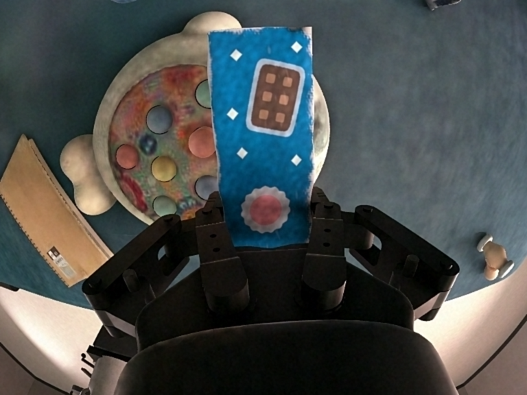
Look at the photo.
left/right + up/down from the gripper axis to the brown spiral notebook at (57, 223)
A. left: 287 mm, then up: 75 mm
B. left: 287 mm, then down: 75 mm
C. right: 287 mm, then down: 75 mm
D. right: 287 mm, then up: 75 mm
B.
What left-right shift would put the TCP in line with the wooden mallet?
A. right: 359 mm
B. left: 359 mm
A.
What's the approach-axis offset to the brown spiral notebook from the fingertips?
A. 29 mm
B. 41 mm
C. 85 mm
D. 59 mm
C.
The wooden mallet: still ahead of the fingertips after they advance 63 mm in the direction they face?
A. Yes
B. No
B.
